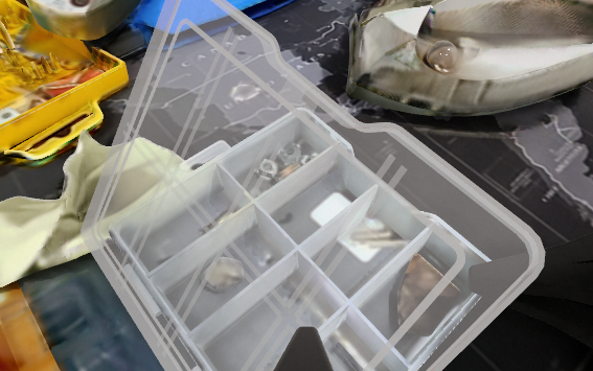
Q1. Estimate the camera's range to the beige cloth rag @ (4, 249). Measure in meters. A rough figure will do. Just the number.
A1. 0.19

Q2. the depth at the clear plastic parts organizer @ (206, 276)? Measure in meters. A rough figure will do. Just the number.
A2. 0.13

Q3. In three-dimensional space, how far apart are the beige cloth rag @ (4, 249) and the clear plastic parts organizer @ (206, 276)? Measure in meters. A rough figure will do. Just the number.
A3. 0.12

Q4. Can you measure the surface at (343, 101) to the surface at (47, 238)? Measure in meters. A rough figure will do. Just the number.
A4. 0.17

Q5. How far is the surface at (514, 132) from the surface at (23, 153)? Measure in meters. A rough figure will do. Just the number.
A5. 0.28

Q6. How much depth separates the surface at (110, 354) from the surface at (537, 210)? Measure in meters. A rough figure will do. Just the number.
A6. 0.03

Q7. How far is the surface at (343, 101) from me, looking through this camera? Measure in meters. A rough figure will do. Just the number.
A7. 0.26

